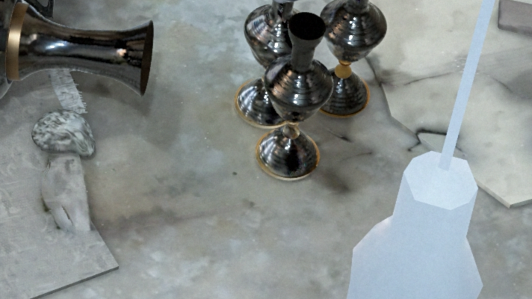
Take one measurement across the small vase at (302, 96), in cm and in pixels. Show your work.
Actual span: about 9.7 cm
Opposite edges: (266, 92), (327, 99)
Apparent span = sqrt((327 - 266)^2 + (99 - 92)^2) = 61 px
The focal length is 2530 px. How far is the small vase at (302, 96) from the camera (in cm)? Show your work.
Distance from the camera = focal length * actual span / apparent span = 2530 * 9.7 / 61 = 402.3 cm
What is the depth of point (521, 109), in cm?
427.2
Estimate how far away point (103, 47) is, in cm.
399.9
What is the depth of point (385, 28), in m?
4.092
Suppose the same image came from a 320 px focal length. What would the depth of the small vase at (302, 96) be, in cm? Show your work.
Distance from the camera = focal length * actual span / apparent span = 320 * 9.7 / 61 = 50.9 cm
